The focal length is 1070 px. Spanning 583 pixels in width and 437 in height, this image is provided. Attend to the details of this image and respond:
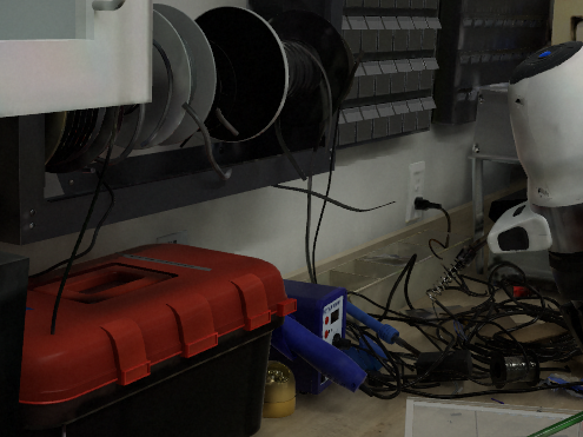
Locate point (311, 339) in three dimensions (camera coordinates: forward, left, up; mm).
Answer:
(1419, -27, -161)

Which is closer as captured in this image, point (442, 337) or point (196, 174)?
point (196, 174)

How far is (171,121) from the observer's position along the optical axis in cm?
127.4

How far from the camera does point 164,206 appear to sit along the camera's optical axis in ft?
4.180

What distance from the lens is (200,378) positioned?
47.75 inches

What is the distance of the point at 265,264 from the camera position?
1325mm

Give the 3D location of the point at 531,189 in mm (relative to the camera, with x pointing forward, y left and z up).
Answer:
(992, -222, 27)

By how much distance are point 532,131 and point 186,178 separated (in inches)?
19.35

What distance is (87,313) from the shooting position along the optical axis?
1.091m

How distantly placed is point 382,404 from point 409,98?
793 mm

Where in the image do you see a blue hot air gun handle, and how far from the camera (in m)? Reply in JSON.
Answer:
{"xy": [342, 365], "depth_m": 1.393}

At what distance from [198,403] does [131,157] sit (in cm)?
39.0

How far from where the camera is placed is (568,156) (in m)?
0.946

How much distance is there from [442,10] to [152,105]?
3.765 feet

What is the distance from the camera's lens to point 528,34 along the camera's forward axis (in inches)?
104.66

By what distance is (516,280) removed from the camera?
1.738 metres

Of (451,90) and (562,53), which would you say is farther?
(451,90)

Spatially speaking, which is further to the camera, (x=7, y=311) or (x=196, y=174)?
(x=196, y=174)
